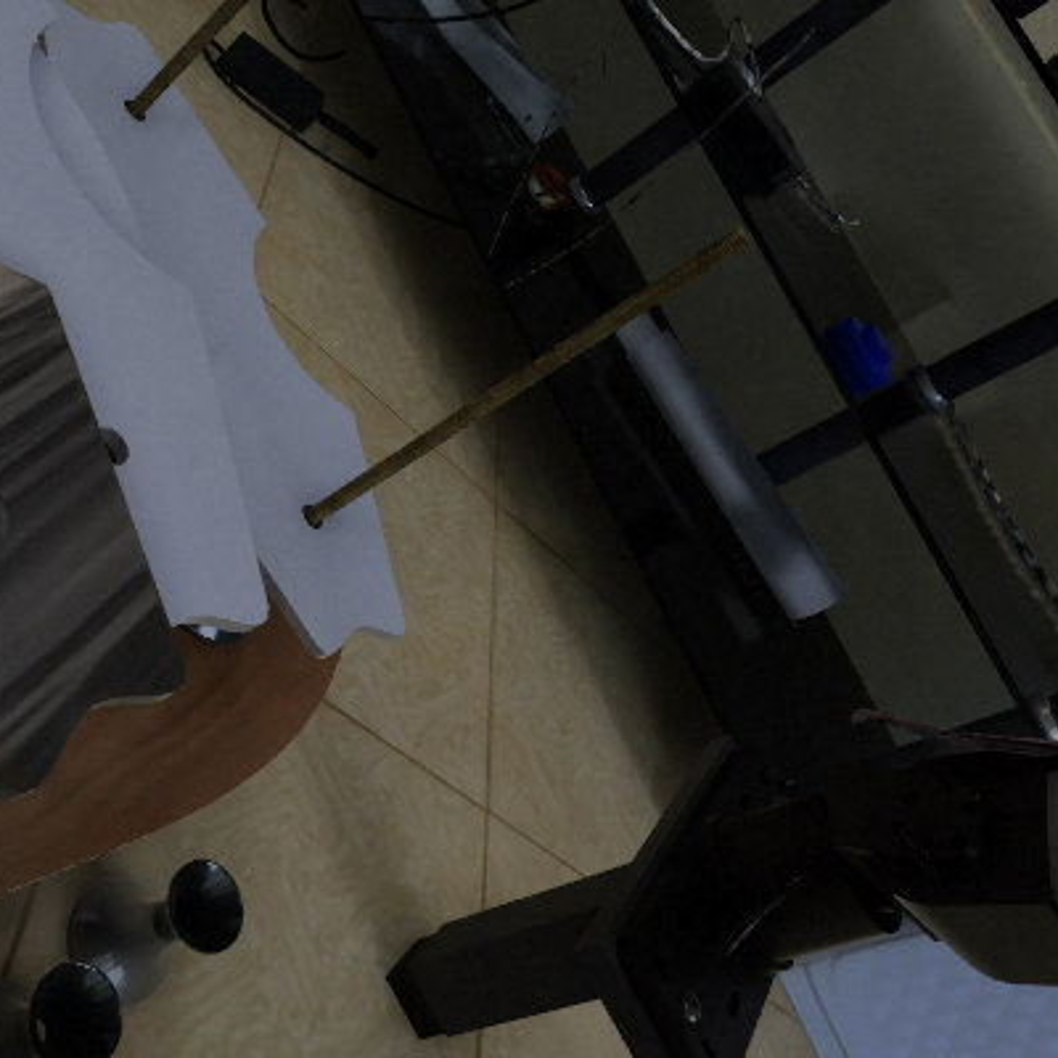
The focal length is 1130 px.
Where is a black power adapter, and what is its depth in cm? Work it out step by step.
Pixel: (281, 80)
Endpoints: (226, 47), (319, 118)
Size in the image = √((319 - 226)² + (118 - 47)²) = 117 px
Actual size ≈ 9.9 cm
Distance from the camera = focal length × actual size / size in the image = 1130 × 9.9 / 117 = 95.6 cm
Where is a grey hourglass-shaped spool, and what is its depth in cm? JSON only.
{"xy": [107, 921], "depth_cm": 47.9}
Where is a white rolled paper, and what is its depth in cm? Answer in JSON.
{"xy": [736, 488], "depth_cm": 102.5}
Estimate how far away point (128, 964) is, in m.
0.475
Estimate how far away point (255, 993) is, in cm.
53.7
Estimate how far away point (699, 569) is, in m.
0.942
